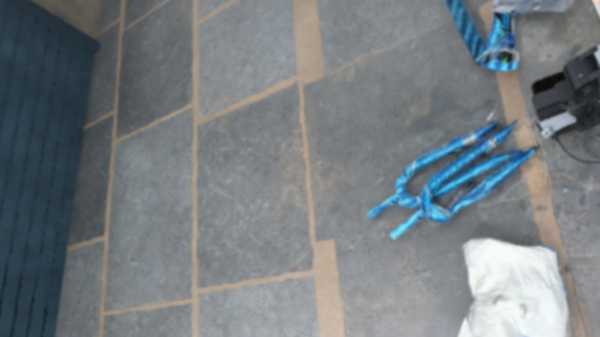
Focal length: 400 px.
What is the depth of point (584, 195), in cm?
108.6
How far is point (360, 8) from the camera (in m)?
1.64
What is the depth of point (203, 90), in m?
2.06
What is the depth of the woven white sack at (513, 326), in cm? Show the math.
True span ≈ 26.6 cm
Opposite edges: (461, 326), (569, 326)
Span in the image = 569 - 461 = 108 px
Depth = focal length × true span / span in the image = 400 × 26.6 / 108 = 98.5 cm
